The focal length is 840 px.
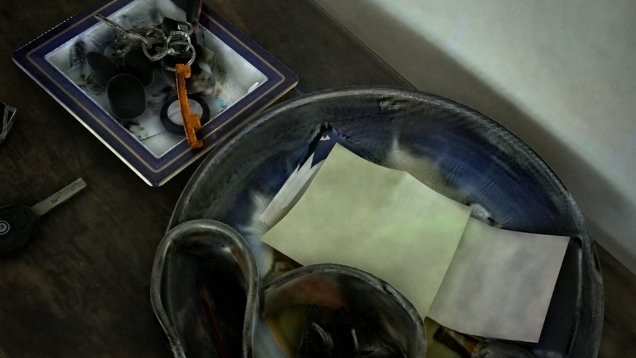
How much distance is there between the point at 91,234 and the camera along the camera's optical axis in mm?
568

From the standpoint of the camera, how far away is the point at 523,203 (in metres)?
0.57

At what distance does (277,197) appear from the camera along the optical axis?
578mm

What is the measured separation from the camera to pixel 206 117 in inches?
24.13

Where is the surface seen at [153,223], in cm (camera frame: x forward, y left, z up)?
(57.6, 11.3, -3.1)

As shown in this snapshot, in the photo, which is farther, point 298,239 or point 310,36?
point 310,36

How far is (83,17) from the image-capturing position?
64.2cm

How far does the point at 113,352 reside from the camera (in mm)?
523

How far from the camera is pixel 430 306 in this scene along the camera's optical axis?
54.1 cm

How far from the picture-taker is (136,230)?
0.57 metres

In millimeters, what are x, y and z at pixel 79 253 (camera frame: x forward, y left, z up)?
(559, 159, -50)

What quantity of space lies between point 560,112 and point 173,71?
274 mm

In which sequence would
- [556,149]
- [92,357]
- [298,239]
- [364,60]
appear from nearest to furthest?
[92,357] → [298,239] → [556,149] → [364,60]

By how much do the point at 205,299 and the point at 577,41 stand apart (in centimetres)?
28.3

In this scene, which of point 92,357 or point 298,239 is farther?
point 298,239

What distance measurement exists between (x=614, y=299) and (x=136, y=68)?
1.231 feet

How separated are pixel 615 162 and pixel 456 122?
0.360 ft
